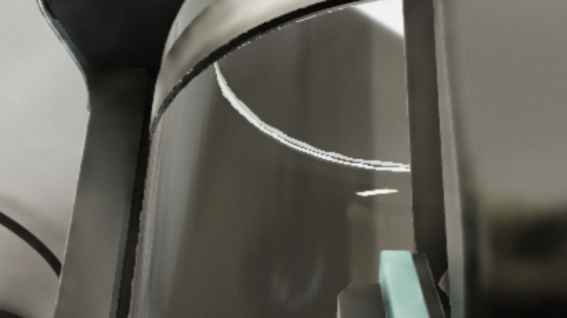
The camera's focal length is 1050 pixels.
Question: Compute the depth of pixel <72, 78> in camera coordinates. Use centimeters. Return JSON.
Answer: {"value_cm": 59.5}

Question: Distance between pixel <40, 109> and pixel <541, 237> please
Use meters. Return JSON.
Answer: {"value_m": 0.536}

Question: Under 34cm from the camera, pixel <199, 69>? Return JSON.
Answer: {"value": true}

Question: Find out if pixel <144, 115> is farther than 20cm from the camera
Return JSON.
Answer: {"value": true}

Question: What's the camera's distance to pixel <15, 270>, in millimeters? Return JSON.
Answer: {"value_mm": 785}

